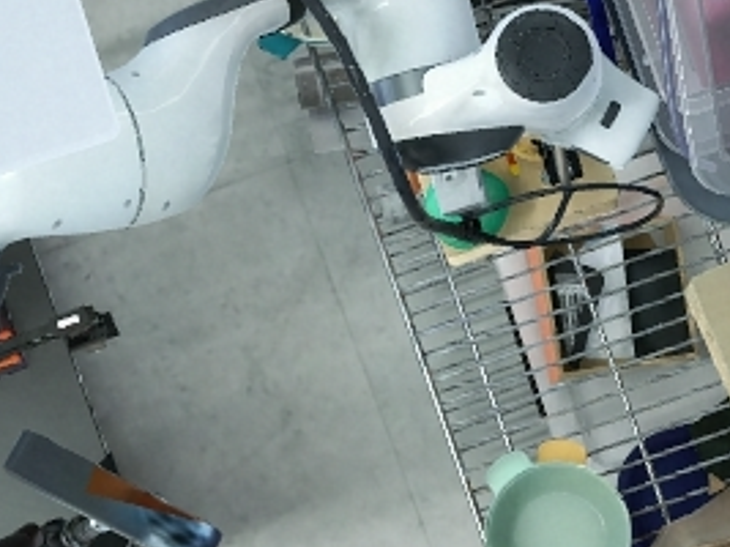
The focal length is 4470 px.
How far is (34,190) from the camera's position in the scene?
10.174ft

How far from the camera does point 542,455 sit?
3635mm

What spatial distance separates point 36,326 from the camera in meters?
3.674

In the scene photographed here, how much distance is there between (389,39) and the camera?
325.3 cm

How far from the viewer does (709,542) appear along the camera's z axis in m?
3.472

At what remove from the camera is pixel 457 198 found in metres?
3.387

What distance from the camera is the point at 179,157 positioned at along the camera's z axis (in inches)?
123.68

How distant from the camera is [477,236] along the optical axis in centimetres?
338.0

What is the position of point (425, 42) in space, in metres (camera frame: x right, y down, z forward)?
(0.044, -0.168, 3.250)

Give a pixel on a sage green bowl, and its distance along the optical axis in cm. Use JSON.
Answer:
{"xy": [534, 521], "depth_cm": 365.4}
